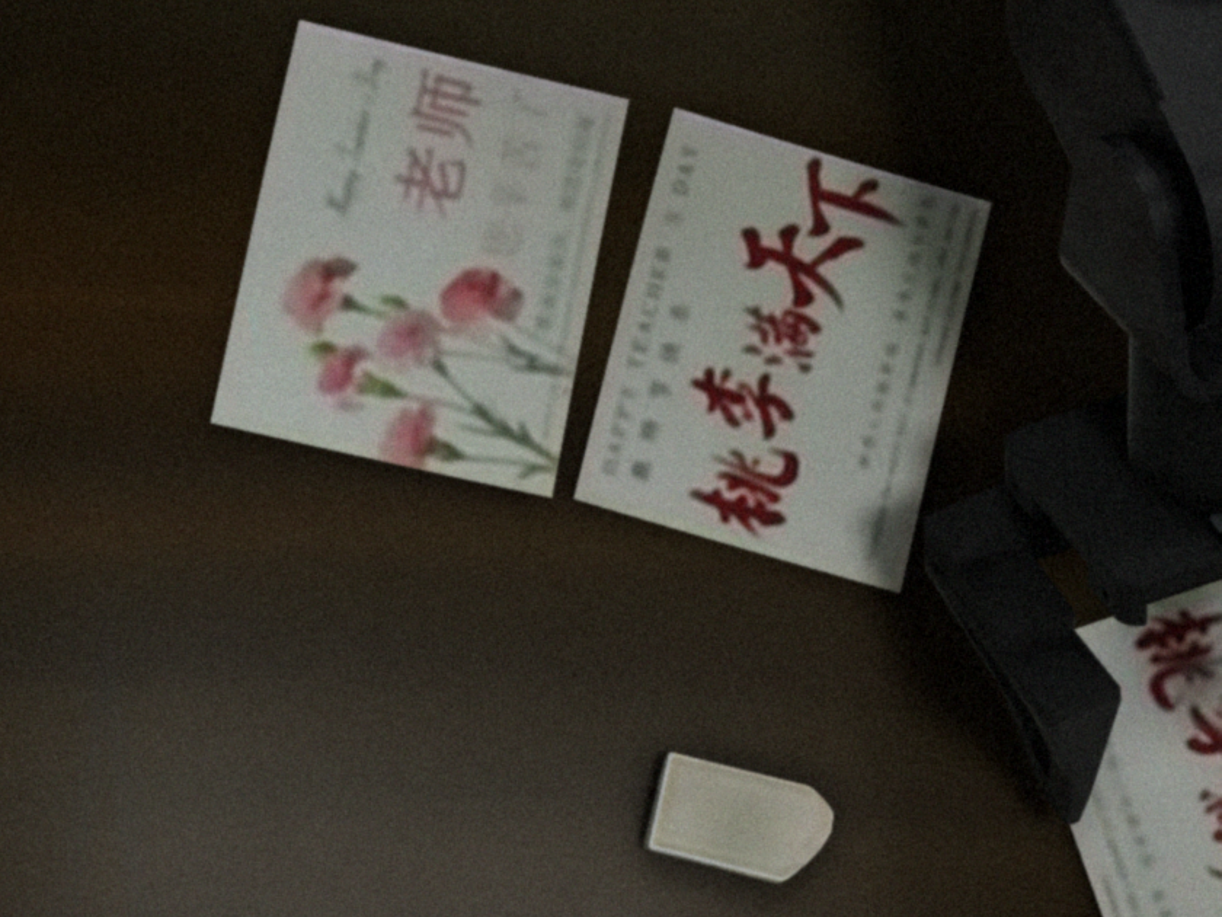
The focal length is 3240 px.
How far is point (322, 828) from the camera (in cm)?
82.4
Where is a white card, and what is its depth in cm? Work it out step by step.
Position in the image: (460, 195)
Edge pixels: (380, 461), (467, 61)
Span in the image = √((467 - 380)² + (461 - 61)²) = 409 px
Real span ≈ 11.0 cm
Distance = focal length × real span / span in the image = 3240 × 11.0 / 409 = 87.1 cm
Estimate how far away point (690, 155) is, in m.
0.866
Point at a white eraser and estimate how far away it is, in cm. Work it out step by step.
Position in the image: (732, 811)
Edge pixels: (654, 800), (824, 842)
Span in the image = √((824 - 654)² + (842 - 800)²) = 175 px
Real span ≈ 4.6 cm
Distance = focal length × real span / span in the image = 3240 × 4.6 / 175 = 85.2 cm
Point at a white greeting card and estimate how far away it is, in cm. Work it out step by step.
Position in the image: (800, 283)
Edge pixels: (735, 547), (836, 157)
Span in the image = √((836 - 735)² + (547 - 157)²) = 403 px
Real span ≈ 11.0 cm
Distance = focal length × real span / span in the image = 3240 × 11.0 / 403 = 88.4 cm
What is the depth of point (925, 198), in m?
0.875
